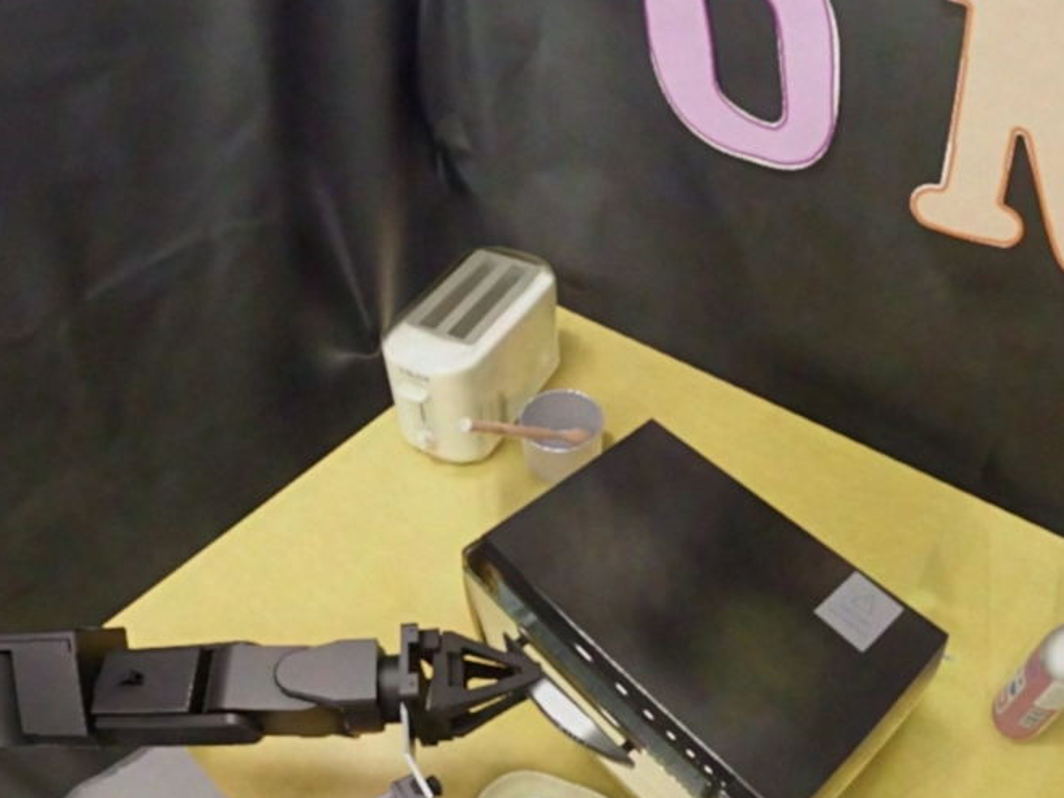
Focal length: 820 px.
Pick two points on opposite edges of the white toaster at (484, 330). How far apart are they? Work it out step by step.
Real size ≈ 28.2 cm
Edges: (403, 434), (540, 259)
Size in pixels = √((540 - 403)² + (434 - 259)²) = 222 px
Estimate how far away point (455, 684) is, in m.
0.556
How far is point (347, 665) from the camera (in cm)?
56.1
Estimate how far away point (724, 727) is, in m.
0.521
